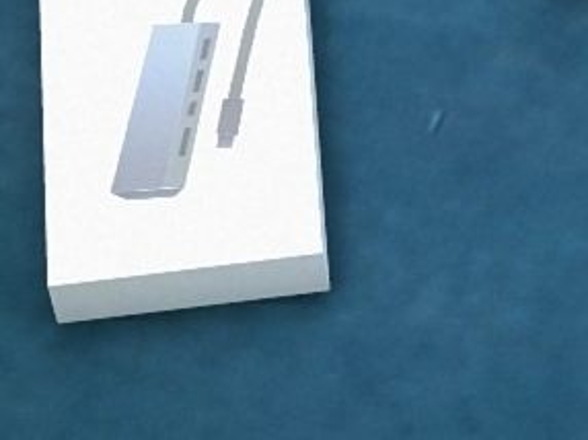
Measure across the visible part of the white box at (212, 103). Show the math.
Real size ≈ 11.0 cm
Opposite edges: (43, 115), (316, 96)
Apparent size = √((316 - 43)² + (115 - 96)²) = 274 px
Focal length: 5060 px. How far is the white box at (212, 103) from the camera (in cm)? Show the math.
Distance = focal length · real size / apparent size = 5060 · 11.0 / 274 = 203.1 cm
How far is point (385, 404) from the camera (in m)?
1.956
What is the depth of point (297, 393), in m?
1.962
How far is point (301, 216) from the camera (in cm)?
198.5
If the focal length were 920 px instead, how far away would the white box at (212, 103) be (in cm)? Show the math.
Distance = focal length · real size / apparent size = 920 · 11.0 / 274 = 36.9 cm
